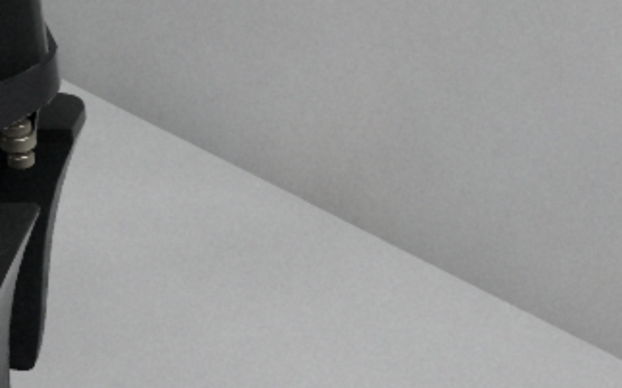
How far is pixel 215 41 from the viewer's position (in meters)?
0.71

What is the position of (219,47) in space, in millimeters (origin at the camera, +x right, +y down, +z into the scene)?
(-94, -148, 706)

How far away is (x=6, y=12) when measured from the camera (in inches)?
4.48

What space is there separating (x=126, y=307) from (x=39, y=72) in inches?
10.22

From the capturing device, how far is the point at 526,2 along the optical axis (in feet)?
1.60

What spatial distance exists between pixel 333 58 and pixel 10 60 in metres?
0.50

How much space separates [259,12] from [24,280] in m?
0.53

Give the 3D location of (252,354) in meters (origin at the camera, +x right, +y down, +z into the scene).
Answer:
(-0.030, 0.081, 0.349)

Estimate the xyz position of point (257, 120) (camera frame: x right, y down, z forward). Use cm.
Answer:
(-5.3, -7.0, 67.3)

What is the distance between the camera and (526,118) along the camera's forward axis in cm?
49.1

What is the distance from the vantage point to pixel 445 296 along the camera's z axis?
1.581 ft

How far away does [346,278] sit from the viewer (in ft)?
1.55

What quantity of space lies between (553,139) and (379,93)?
14.5 cm

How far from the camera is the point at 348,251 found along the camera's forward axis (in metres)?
0.52

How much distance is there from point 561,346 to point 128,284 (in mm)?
264

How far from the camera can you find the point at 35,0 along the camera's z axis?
0.405ft

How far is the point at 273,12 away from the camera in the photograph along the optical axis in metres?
0.65

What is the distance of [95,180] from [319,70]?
214 millimetres
